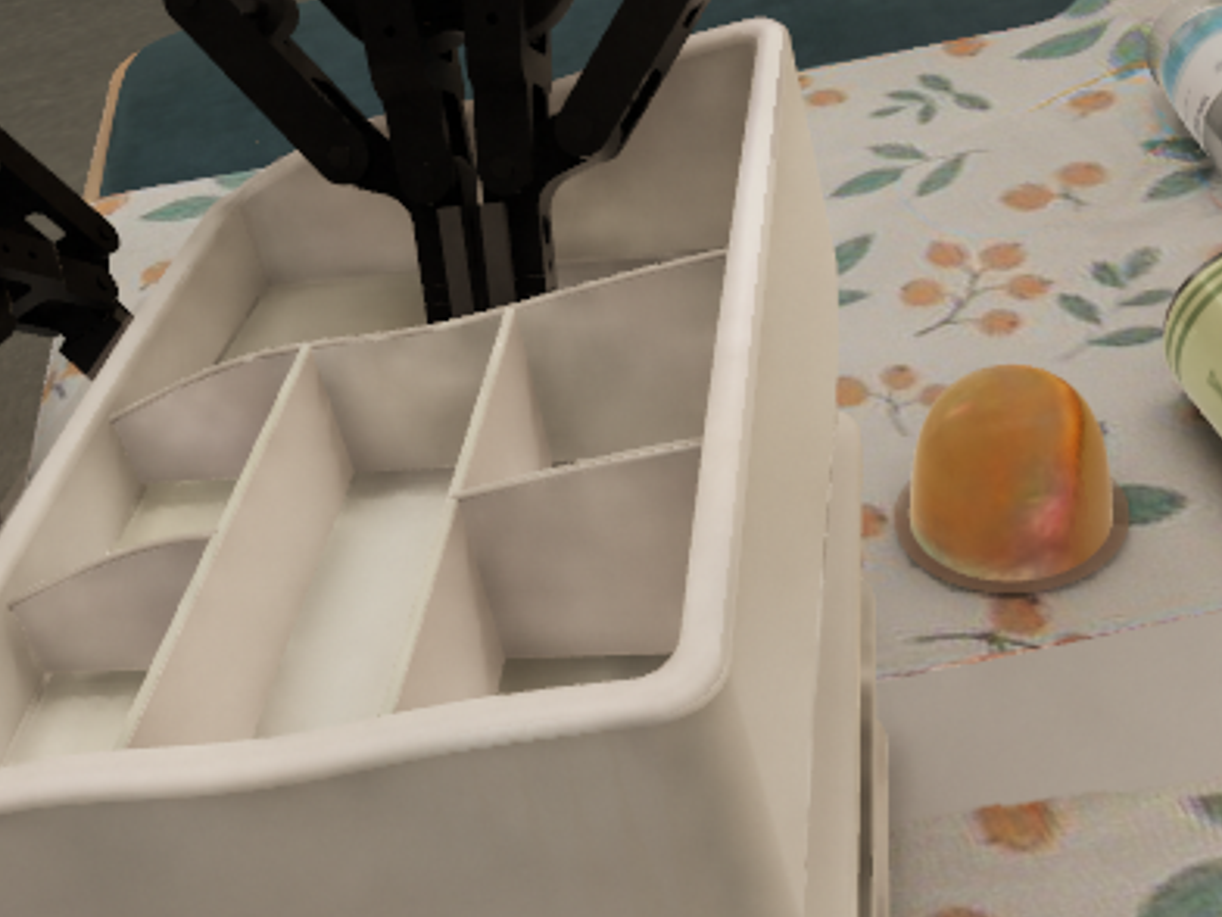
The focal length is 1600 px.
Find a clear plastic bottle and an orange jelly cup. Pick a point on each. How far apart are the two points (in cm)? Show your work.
Clear plastic bottle: at (1192, 57), depth ≈ 74.9 cm
Orange jelly cup: at (1027, 485), depth ≈ 54.3 cm
Gap in the image plane ≈ 23.7 cm
Depth gap = 74.9 − 54.3 = 20.6 cm
Straight-line distance = √(gap in the image plane² + depth gap²) = √(23.7² + 20.6²) = 31.4 cm
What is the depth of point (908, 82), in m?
0.871
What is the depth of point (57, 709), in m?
0.311
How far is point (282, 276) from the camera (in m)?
0.420
